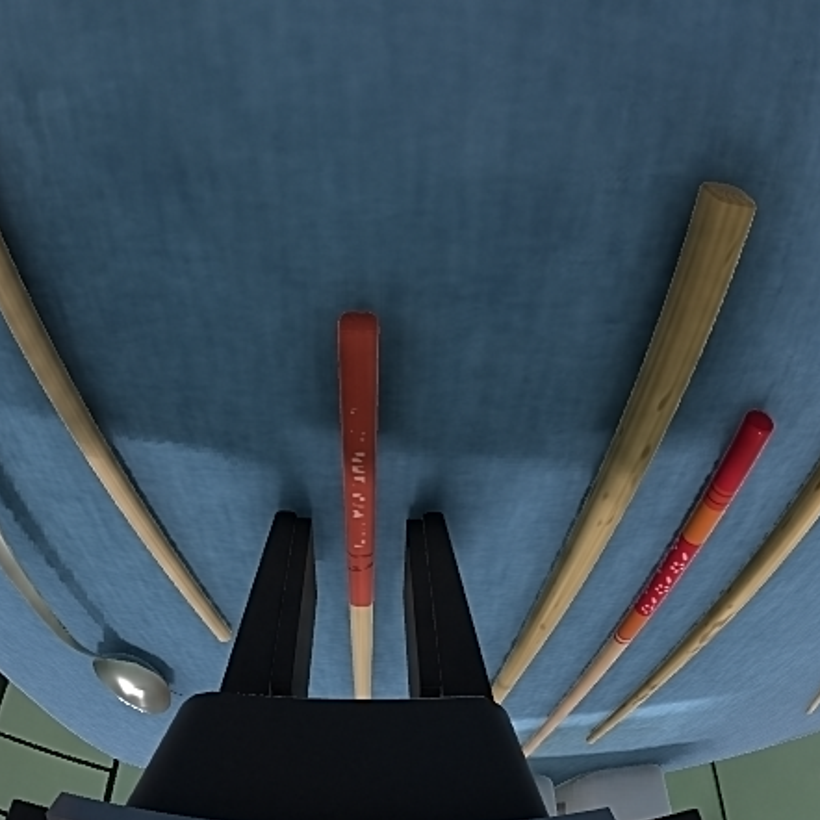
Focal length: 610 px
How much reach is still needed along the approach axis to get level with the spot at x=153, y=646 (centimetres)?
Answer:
approx. 2.4 centimetres
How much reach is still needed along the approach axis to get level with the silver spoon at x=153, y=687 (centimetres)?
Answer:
approx. 2.7 centimetres
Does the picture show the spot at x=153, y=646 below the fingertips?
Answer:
yes
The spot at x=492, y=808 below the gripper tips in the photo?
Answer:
yes
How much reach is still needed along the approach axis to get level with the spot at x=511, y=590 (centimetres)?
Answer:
approx. 0.8 centimetres
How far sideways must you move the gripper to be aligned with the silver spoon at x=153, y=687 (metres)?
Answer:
left: 0.073 metres
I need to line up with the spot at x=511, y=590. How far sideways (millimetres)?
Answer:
right: 36 millimetres
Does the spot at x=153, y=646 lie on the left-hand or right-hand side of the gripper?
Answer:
left
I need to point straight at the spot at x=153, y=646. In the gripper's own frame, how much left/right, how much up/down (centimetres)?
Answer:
left: 6.5 centimetres, then down: 6.5 centimetres
